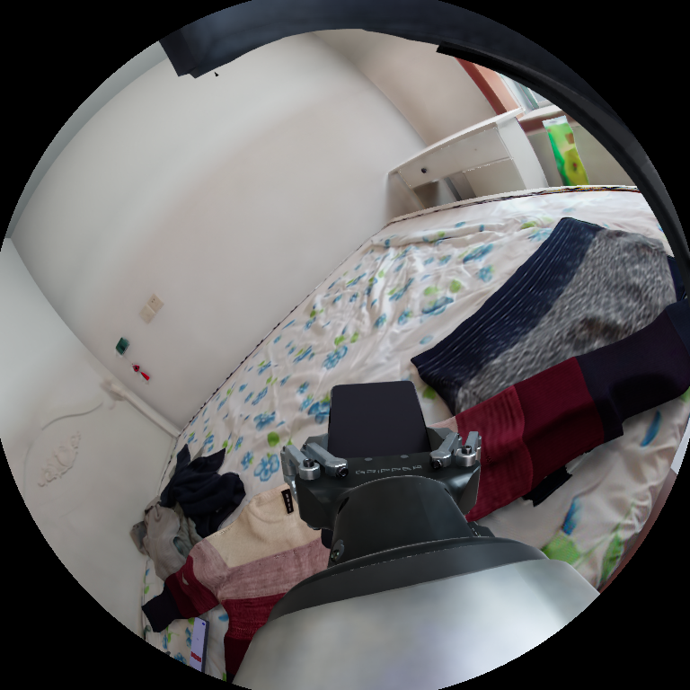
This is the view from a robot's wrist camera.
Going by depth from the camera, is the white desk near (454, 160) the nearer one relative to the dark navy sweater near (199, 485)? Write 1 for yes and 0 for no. 0
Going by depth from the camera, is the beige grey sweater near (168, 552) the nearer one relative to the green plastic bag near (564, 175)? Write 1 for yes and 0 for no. 1
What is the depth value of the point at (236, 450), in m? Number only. 0.679
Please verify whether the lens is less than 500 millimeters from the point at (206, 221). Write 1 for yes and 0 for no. 0
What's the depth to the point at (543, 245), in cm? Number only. 37.8
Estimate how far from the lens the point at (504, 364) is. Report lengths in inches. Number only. 12.6
